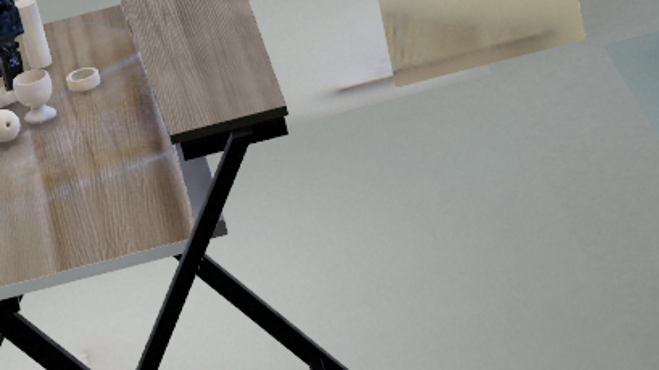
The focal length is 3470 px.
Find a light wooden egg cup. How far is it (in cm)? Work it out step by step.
Pixel: (39, 81)
Opposite edges: (27, 70), (44, 121)
Apparent span = √((44 − 27)² + (121 − 70)²) = 54 px
Physical span ≈ 7.2 cm
Distance = focal length × physical span ÷ apparent span = 3470 × 7.2 ÷ 54 = 462.7 cm
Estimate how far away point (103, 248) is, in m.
4.107
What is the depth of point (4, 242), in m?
4.189
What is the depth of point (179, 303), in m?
4.085
